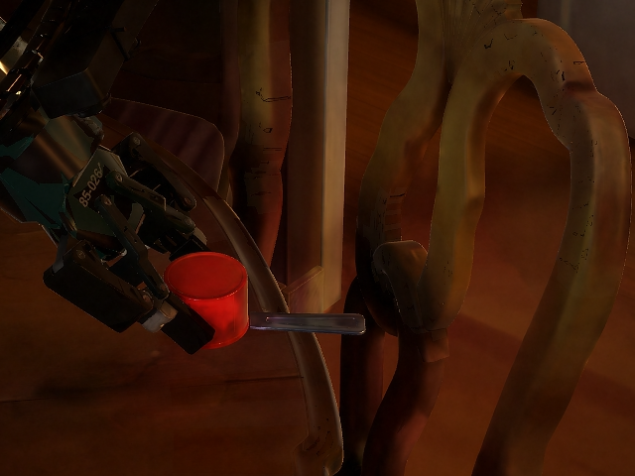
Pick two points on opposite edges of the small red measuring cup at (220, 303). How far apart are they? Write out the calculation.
Real size: about 5.9 cm
Opposite edges: (191, 252), (240, 338)
Apparent size = sqrt((240 - 191)^2 + (338 - 252)^2) = 99 px
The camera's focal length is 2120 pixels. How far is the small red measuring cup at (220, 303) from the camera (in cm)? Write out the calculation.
Depth = focal length * real size / apparent size = 2120 * 5.9 / 99 = 126.3 cm
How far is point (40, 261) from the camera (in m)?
1.400
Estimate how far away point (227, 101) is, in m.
2.127
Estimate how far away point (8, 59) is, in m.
1.177
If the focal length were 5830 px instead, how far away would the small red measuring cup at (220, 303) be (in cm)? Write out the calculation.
Depth = focal length * real size / apparent size = 5830 * 5.9 / 99 = 347.4 cm
